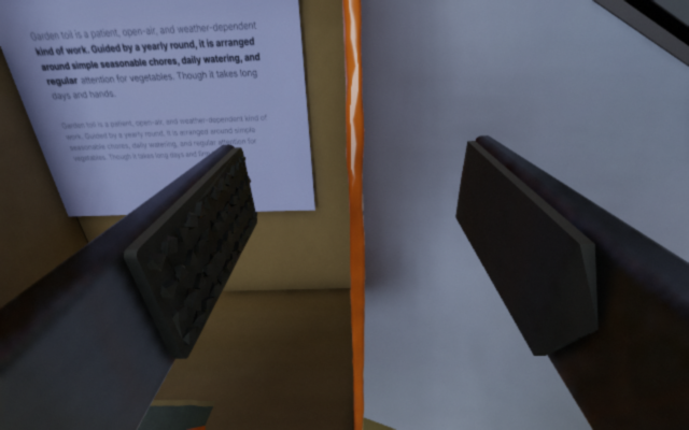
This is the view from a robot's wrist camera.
The Euclidean distance from the gripper fingertips to point (535, 90) is 214 millimeters.
Aligning the TCP with point (9, 285) requires a shift to the left.
With respect to the gripper tips, the lateral displacement of point (657, 176) is 249 millimeters right.
To point straight at point (9, 285), the robot's hand shifts in its camera picture down.
The camera depth at point (657, 176) is 254 millimeters.
Point (9, 285) lies ahead of the gripper tips, along the gripper axis, by 71 millimeters.
